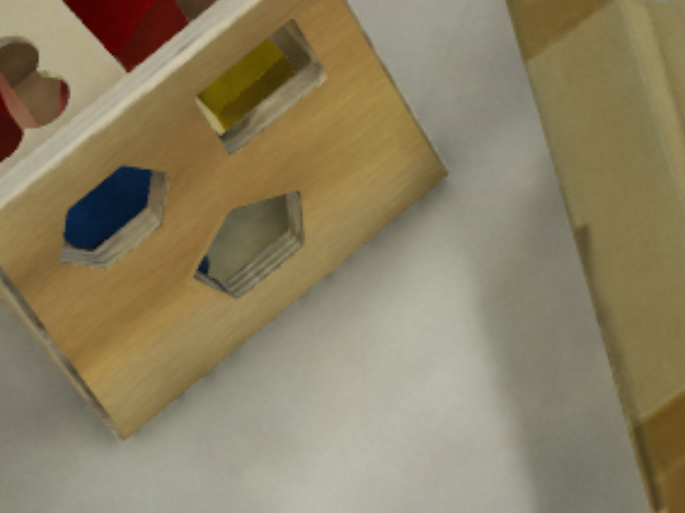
**Question:** What distance separates the wooden shape sorter box at (144, 284) from the camera?
[1] 0.5 m
[2] 2.0 m
[3] 1.0 m
[4] 0.3 m
**Answer:** 2

**Question:** What's the distance to pixel (369, 117) from the camera position?
[1] 2.0 m
[2] 5.3 m
[3] 3.2 m
**Answer:** 1

**Question:** For this image, determine the depth of pixel (666, 127).
[1] 3.1 m
[2] 1.1 m
[3] 1.9 m
[4] 0.7 m
**Answer:** 3

